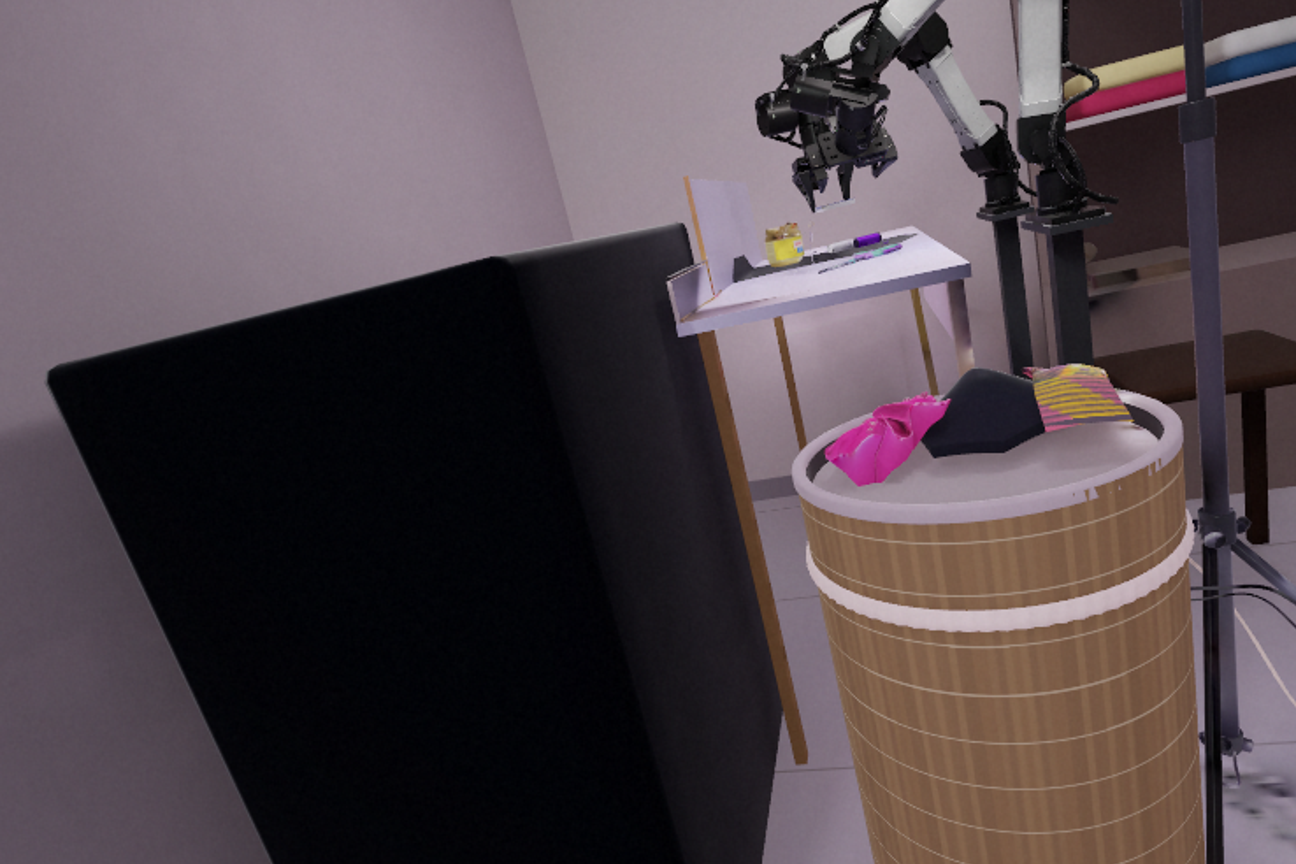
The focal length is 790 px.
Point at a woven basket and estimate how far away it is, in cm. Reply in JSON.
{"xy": [1036, 610], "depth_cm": 71.1}
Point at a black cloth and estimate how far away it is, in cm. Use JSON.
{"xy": [1007, 417], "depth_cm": 83.4}
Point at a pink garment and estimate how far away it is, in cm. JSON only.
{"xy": [877, 453], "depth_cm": 85.8}
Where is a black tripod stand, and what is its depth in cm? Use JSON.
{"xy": [1205, 290], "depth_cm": 89.5}
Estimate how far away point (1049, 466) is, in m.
0.796
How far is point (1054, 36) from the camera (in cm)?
108.2
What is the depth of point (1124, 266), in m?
1.894
